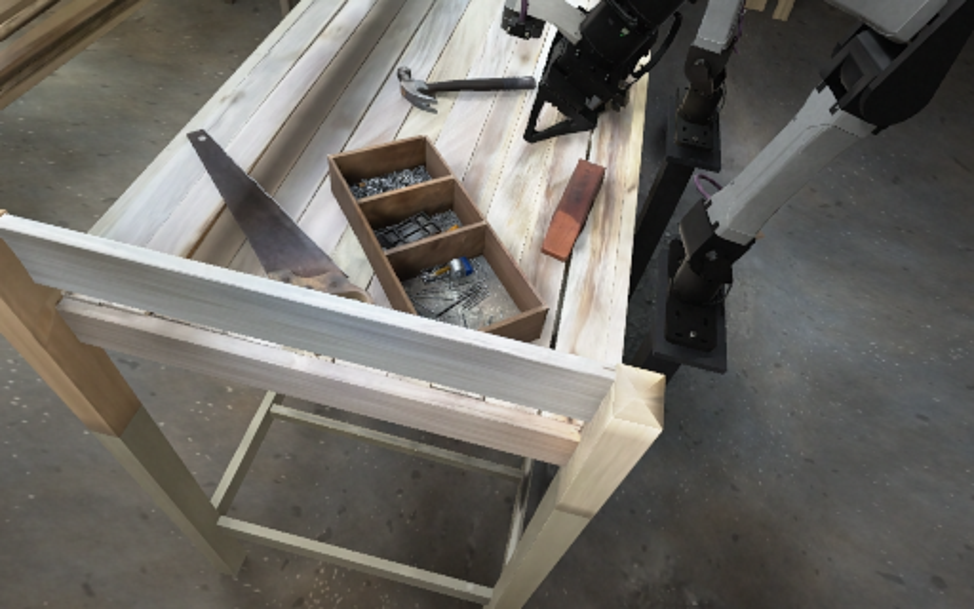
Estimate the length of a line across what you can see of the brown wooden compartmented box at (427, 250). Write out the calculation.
True size ~ 17.9 cm
Edge pixels: (380, 284), (481, 213)
Size in the image = sqrt((481 - 380)**2 + (284 - 213)**2) = 123 px
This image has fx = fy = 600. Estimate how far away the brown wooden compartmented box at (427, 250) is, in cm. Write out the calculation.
Depth = focal length * true size / size in the image = 600 * 17.9 / 123 = 87.3 cm
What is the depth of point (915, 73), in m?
0.56
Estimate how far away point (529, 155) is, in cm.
107.9
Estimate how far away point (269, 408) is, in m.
1.67
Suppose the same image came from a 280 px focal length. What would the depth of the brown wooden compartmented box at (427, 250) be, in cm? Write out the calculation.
Depth = focal length * true size / size in the image = 280 * 17.9 / 123 = 40.7 cm
